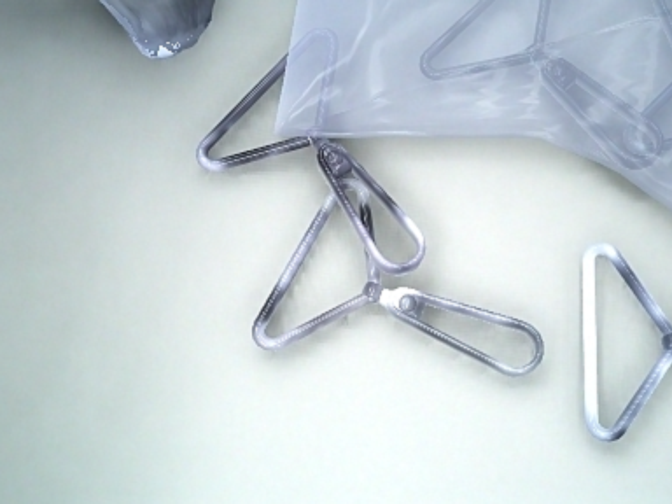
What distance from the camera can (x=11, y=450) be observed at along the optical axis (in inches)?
8.71

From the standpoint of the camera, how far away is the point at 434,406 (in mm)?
224

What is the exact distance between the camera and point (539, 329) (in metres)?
0.23

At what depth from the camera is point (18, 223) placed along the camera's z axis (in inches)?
9.42

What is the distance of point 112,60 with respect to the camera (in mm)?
254

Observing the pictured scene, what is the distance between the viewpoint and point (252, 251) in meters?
0.24

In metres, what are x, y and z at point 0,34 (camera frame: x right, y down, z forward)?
(-0.087, -0.057, 0.257)

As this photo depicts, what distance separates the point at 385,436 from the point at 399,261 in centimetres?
4.2

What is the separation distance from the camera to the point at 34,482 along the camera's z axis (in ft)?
0.72

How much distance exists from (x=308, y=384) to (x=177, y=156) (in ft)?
0.22

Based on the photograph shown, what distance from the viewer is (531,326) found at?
225 millimetres

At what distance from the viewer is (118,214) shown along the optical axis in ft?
0.79

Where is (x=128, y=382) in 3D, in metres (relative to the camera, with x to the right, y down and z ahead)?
(-0.048, 0.030, 0.226)

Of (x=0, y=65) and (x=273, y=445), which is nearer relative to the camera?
(x=273, y=445)

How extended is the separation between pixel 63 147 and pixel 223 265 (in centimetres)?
5.1

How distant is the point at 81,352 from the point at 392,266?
0.247 ft

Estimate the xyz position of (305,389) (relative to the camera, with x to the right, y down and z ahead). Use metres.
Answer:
(-0.007, 0.032, 0.226)

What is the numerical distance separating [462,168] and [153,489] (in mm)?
107

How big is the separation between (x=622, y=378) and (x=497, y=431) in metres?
0.03

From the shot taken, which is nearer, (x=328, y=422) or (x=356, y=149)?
(x=328, y=422)
